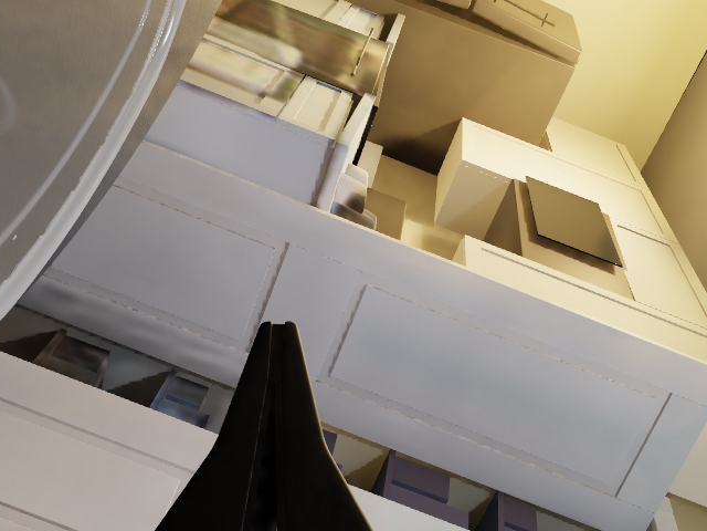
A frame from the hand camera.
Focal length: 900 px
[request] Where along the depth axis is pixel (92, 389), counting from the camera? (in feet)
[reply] Around 6.5 feet.
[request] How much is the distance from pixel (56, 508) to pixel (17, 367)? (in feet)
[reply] Around 1.2 feet.
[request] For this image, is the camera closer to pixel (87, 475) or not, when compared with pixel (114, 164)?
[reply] No.
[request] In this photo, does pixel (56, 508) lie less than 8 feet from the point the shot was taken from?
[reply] Yes.
